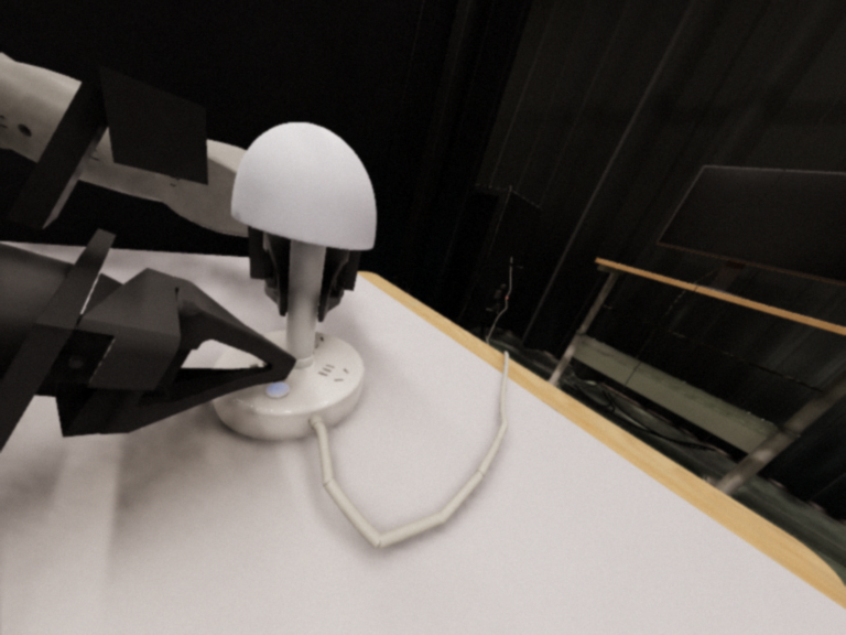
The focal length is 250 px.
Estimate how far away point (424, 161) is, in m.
1.319
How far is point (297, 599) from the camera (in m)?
0.113
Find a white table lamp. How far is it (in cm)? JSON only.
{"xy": [321, 175], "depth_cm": 13.0}
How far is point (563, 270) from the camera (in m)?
1.748
